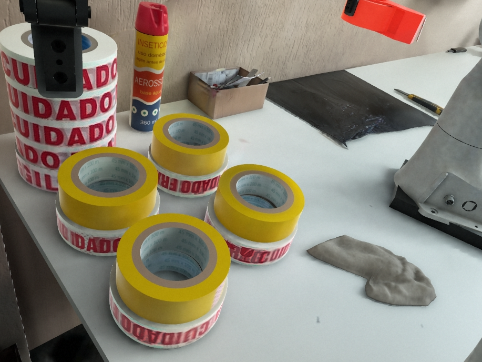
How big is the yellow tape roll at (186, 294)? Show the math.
True size ≈ 12.2 cm
Opposite edges: (116, 268), (229, 268)
Apparent size = 229 − 116 = 113 px
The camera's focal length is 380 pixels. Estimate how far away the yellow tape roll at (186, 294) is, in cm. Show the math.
Distance from the camera = focal length × true size ÷ apparent size = 380 × 12.2 ÷ 113 = 41.0 cm
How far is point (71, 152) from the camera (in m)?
0.545
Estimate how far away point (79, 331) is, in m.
1.169
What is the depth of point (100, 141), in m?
0.566
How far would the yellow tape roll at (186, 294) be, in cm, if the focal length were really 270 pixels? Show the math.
Distance from the camera = focal length × true size ÷ apparent size = 270 × 12.2 ÷ 113 = 29.2 cm
